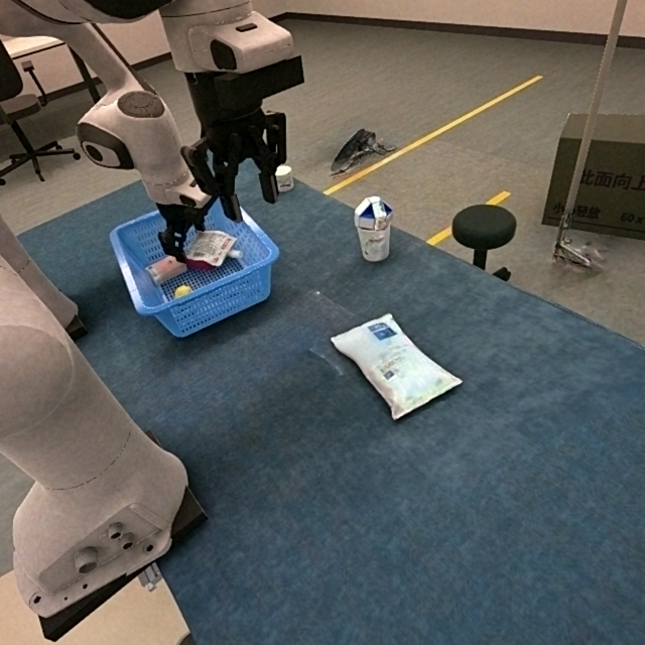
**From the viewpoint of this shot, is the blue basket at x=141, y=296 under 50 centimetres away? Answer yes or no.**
no

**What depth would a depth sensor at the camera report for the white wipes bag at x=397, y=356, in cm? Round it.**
71 centimetres

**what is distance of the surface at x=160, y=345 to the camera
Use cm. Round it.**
85 centimetres

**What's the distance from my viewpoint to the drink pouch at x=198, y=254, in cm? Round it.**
98 centimetres

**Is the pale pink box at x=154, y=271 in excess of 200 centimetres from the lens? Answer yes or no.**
no

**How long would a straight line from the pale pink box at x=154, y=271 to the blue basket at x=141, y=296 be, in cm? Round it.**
21 centimetres

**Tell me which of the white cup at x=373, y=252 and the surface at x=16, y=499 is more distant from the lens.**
the surface at x=16, y=499

